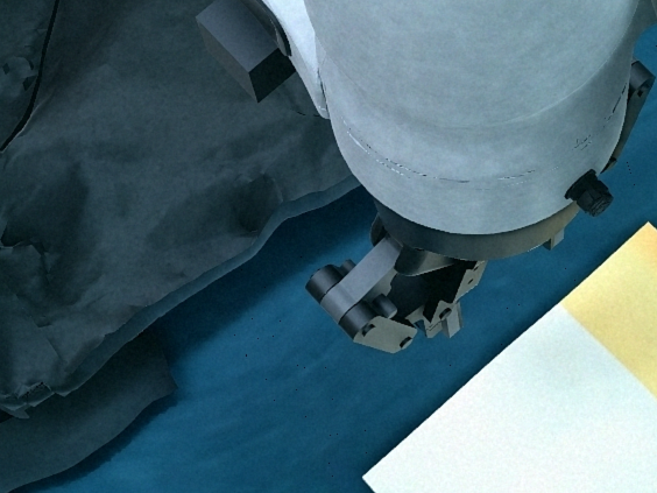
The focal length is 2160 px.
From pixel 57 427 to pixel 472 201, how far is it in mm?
317

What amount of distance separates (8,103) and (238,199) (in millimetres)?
107

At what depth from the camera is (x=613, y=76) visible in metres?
0.58

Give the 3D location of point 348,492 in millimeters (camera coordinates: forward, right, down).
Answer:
(859, 8, 97)

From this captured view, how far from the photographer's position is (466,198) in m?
0.60

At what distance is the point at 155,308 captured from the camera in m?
0.84

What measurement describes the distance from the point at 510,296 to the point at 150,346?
0.482 ft

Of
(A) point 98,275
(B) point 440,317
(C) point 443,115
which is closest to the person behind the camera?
(C) point 443,115

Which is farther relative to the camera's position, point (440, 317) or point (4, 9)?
point (4, 9)

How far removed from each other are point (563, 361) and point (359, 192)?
0.11 meters

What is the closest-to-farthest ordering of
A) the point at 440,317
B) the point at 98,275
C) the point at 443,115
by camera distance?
the point at 443,115 → the point at 440,317 → the point at 98,275

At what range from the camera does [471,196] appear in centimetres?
59.6

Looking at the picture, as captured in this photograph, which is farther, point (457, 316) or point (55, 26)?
point (55, 26)

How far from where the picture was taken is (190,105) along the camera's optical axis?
850mm

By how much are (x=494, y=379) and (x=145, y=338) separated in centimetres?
14.1

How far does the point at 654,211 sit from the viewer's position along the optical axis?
885mm

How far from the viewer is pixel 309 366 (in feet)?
2.88

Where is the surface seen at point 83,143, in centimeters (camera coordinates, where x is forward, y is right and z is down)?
(85.1, -9.6, -4.0)

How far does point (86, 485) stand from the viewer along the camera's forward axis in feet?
2.85

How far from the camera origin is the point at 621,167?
2.927 ft

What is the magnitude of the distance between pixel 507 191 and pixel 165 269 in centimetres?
27.3

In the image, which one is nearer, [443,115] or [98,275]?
[443,115]

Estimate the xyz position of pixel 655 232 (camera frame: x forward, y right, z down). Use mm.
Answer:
(875, 132, -6)
